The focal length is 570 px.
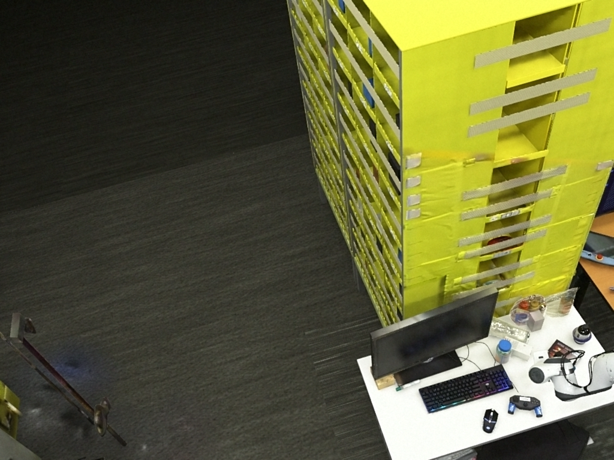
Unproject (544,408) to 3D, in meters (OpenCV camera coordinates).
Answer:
(1.129, 0.850, 2.725)

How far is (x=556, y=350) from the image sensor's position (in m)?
2.884

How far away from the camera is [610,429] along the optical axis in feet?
10.921

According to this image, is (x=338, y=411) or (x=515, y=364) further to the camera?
(x=338, y=411)

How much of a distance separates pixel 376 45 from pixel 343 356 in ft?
7.831

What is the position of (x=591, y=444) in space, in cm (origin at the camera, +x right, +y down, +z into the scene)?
(163.0, 123.1, 328.9)

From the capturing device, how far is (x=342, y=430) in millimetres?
3534

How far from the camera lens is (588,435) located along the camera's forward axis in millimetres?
3314

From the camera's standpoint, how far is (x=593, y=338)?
2927mm

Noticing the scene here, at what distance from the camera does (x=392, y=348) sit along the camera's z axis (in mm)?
2625

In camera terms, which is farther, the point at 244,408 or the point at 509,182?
the point at 244,408

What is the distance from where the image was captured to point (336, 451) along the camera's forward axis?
3.454 meters

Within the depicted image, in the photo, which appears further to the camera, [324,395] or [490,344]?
[324,395]

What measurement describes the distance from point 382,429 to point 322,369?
108.6 centimetres

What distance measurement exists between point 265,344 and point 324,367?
459 millimetres

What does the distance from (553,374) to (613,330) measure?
1603 mm

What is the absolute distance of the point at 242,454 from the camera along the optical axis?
3.518 m

